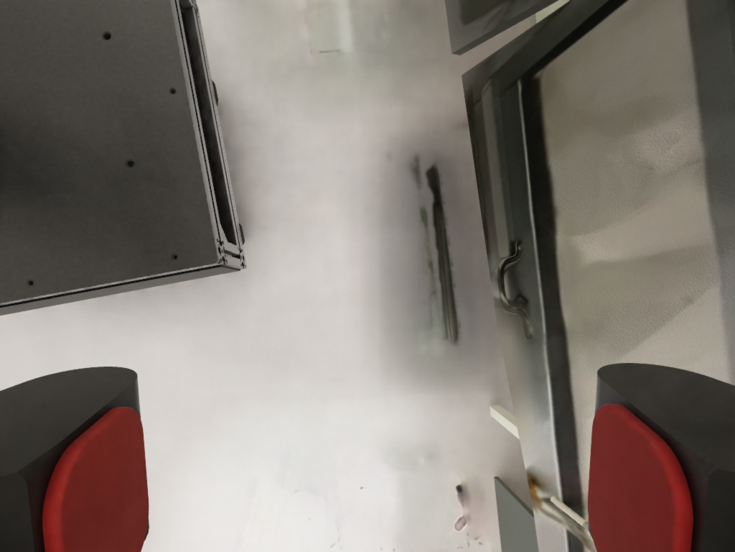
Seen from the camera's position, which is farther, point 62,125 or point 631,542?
point 62,125

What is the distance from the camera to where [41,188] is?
58.8cm

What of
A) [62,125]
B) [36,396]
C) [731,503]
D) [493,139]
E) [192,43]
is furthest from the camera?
[192,43]

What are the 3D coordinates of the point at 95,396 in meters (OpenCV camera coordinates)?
(-0.055, 0.025, 0.085)

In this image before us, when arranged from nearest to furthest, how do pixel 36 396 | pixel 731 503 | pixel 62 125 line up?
pixel 731 503
pixel 36 396
pixel 62 125

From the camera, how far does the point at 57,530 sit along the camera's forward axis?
0.208 feet

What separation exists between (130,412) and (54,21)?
0.755 metres

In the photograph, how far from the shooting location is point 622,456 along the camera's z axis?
78 millimetres

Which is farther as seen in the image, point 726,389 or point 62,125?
point 62,125

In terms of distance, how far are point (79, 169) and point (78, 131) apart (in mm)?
54

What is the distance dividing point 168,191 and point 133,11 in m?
0.267

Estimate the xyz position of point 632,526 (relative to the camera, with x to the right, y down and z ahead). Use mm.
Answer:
(47, 45, 75)

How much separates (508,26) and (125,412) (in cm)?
45.1

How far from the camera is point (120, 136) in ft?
1.960

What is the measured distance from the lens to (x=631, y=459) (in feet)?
0.246

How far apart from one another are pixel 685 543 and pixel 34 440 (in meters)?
0.103

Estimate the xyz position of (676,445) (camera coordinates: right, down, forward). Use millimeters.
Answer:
(49, 27, 67)

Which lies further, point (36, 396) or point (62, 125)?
point (62, 125)

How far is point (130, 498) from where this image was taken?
8.6 centimetres

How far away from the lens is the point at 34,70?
23.33 inches

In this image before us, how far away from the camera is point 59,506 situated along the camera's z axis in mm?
64

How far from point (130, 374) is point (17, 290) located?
2.123 ft

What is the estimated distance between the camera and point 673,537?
63 mm
